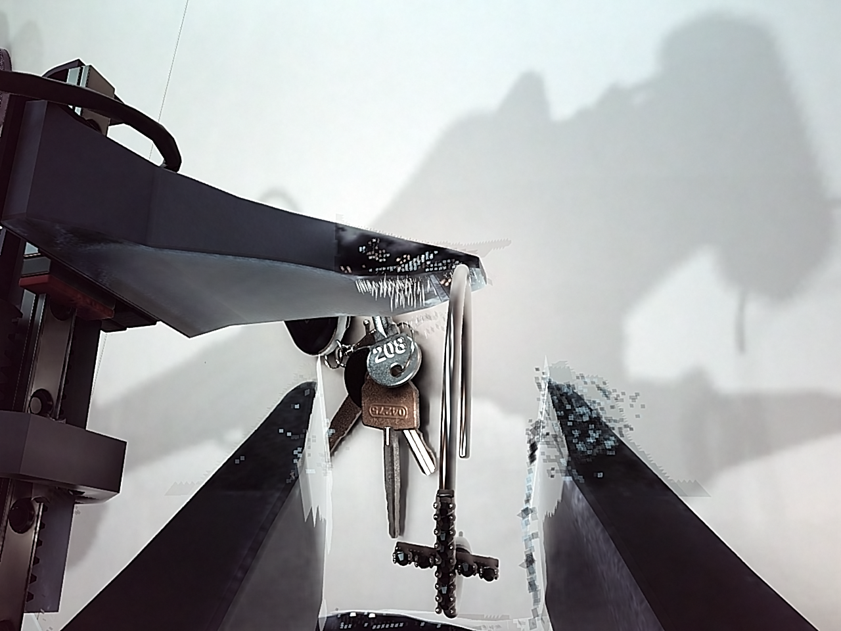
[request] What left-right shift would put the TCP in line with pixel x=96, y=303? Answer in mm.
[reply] 67 millimetres left
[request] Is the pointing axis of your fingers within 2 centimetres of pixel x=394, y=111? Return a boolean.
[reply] false
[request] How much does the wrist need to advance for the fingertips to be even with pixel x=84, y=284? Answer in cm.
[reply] approximately 5.9 centimetres
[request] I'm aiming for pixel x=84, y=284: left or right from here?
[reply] left
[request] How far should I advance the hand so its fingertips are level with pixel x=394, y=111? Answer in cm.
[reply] approximately 24.2 centimetres
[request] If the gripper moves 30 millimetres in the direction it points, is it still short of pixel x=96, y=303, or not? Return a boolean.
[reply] true
